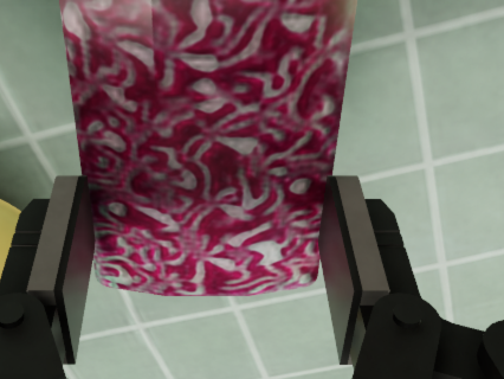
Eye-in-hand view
Q: lateral delta fingertips to pixel (x=133, y=319)
Round it. Don't use digits.
A: Left three centimetres.
Q: The gripper tips — how far from pixel (x=120, y=328)? Round it. Don't use digits.
A: Thirteen centimetres.
Q: How much more must the gripper move forward for its fingers to be level with pixel (x=133, y=319)? Round it. Don't use digits.
A: Six centimetres.
